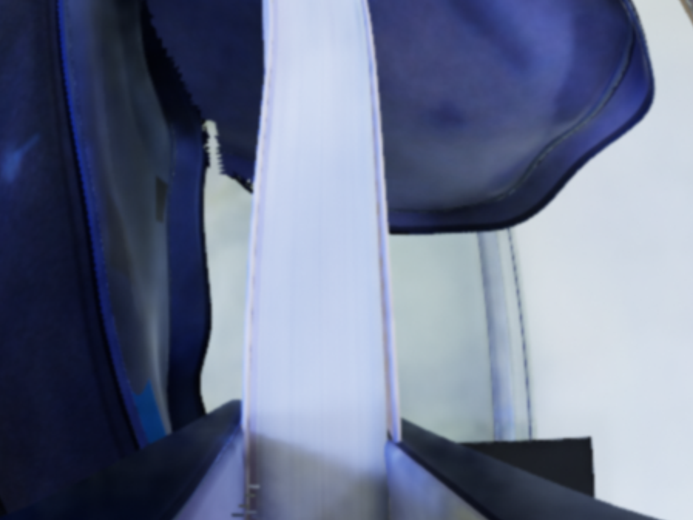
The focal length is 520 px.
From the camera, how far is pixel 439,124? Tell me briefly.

The camera is separated from pixel 439,124 by 25.7 cm.

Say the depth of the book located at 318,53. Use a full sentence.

The photo places the book located at 318,53 at a depth of 8.2 cm.

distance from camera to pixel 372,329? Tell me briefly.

From the lens, pixel 372,329 is about 6.0 cm away.

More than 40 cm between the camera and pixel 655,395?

Yes.

